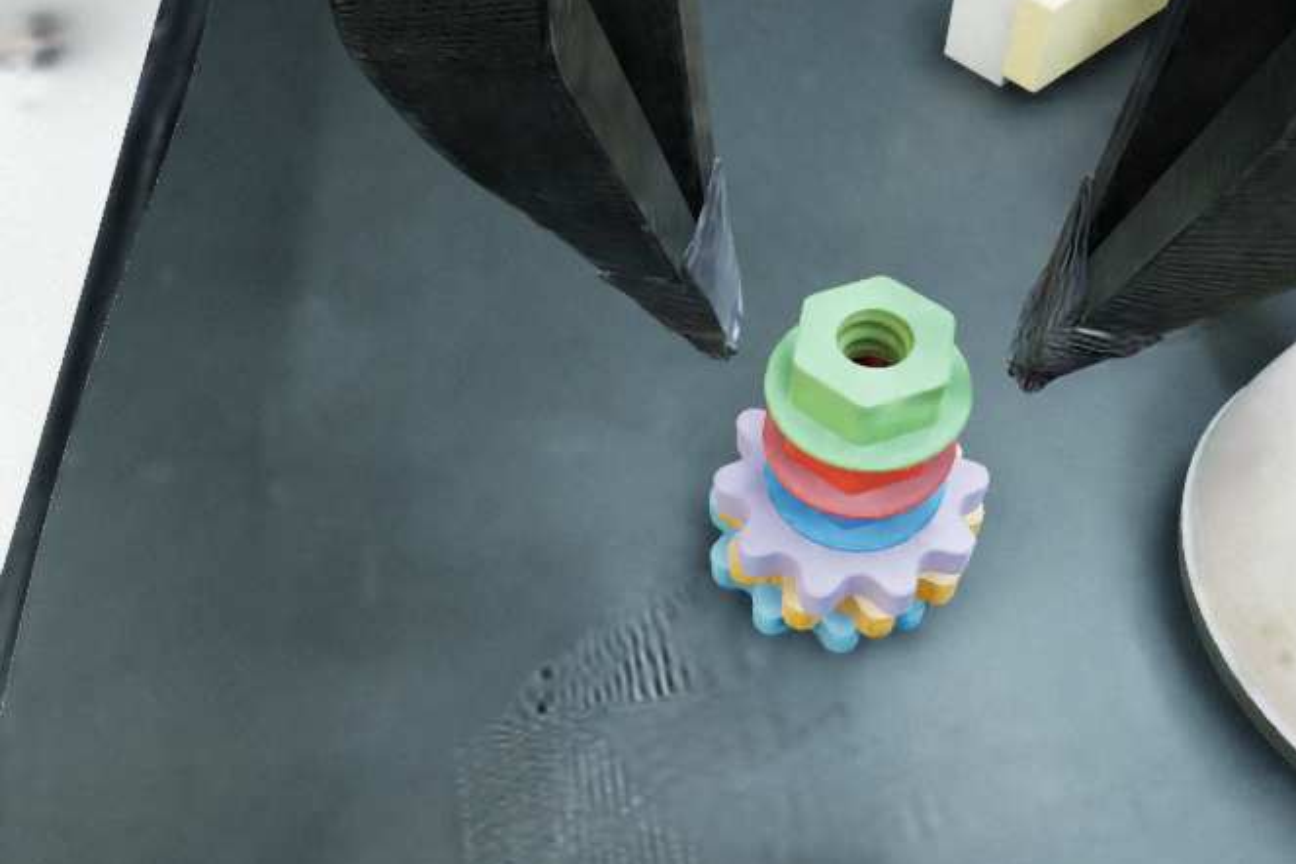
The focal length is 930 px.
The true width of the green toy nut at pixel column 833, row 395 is 0.034 m.
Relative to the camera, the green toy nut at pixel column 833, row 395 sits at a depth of 0.142 m.
